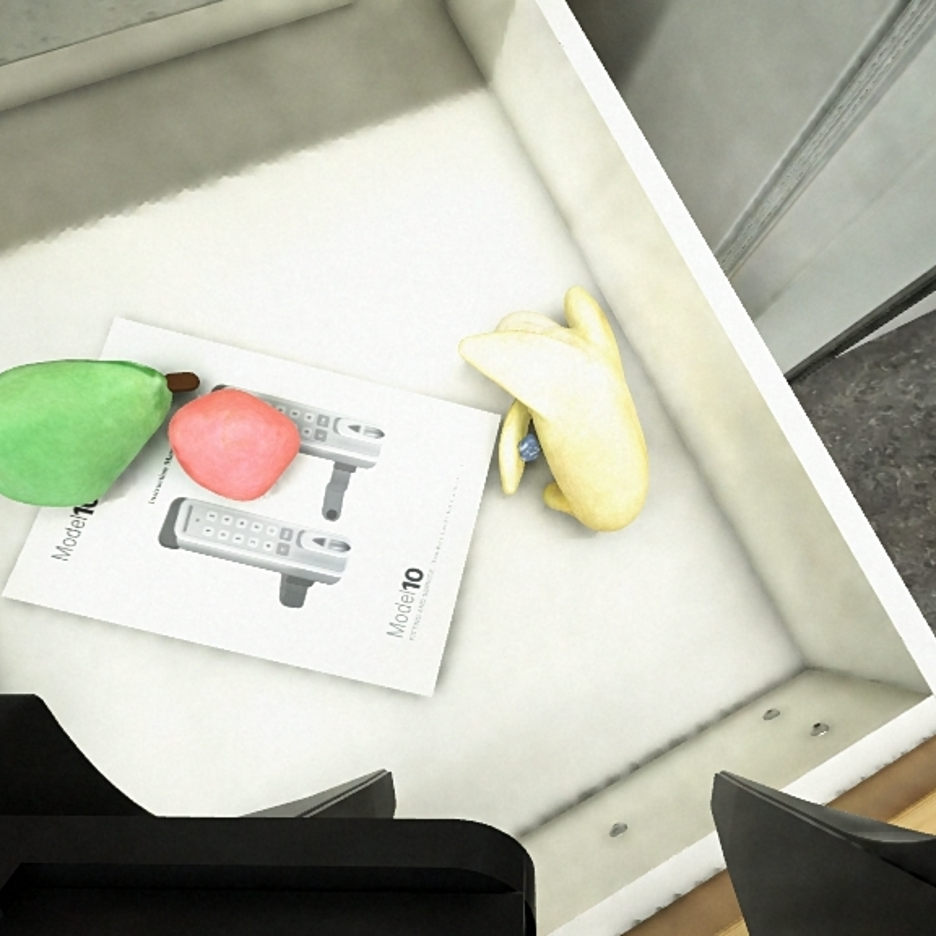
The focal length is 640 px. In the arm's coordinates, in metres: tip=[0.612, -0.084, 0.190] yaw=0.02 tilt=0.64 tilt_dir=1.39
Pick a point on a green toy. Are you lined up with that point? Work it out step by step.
Green toy: pixel (93, 405)
Spot straight below the gripper: (498, 684)
Offset right in the picture: about -0.184 m
Offset up in the picture: about 0.130 m
Picture right, in the arm's axes = (cos(yaw), sin(yaw)) = (cos(0.02), sin(0.02)) = (1.000, 0.020)
Picture up, in the arm's axes = (-sin(yaw), cos(yaw)) = (-0.020, 1.000)
Move = offset right * picture right + offset up * picture up = -0.184 * (1.000, 0.020) + 0.130 * (-0.020, 1.000) = (-0.187, 0.126) m
Target = tip + move = (0.612, -0.084) + (-0.187, 0.126) = (0.425, 0.042) m
Distance to move = sqrt((-0.187)^2 + 0.126^2) = 0.225 m
Lined up (within 0.02 m)? 0.225 >= 0.02, so no
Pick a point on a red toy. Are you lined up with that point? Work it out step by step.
Red toy: pixel (246, 436)
Spot straight below the gripper: (498, 684)
Offset right in the picture: about -0.117 m
Offset up in the picture: about 0.116 m
Picture right, in the arm's axes = (cos(yaw), sin(yaw)) = (cos(0.02), sin(0.02)) = (1.000, 0.020)
Picture up, in the arm's axes = (-sin(yaw), cos(yaw)) = (-0.020, 1.000)
Move = offset right * picture right + offset up * picture up = -0.117 * (1.000, 0.020) + 0.116 * (-0.020, 1.000) = (-0.119, 0.114) m
Target = tip + move = (0.612, -0.084) + (-0.119, 0.114) = (0.493, 0.030) m
Distance to move = sqrt((-0.119)^2 + 0.114^2) = 0.165 m
Lined up (within 0.02 m)? 0.165 >= 0.02, so no
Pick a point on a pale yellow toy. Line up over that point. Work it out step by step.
Pale yellow toy: pixel (576, 361)
Spot straight below the gripper: (498, 684)
Offset right in the picture: about 0.034 m
Offset up in the picture: about 0.154 m
Picture right, in the arm's axes = (cos(yaw), sin(yaw)) = (cos(0.02), sin(0.02)) = (1.000, 0.020)
Picture up, in the arm's axes = (-sin(yaw), cos(yaw)) = (-0.020, 1.000)
Move = offset right * picture right + offset up * picture up = 0.034 * (1.000, 0.020) + 0.154 * (-0.020, 1.000) = (0.031, 0.155) m
Target = tip + move = (0.612, -0.084) + (0.031, 0.155) = (0.643, 0.071) m
Distance to move = sqrt(0.031^2 + 0.155^2) = 0.158 m
Lined up already (within 0.02 m)? 0.158 >= 0.02, so no
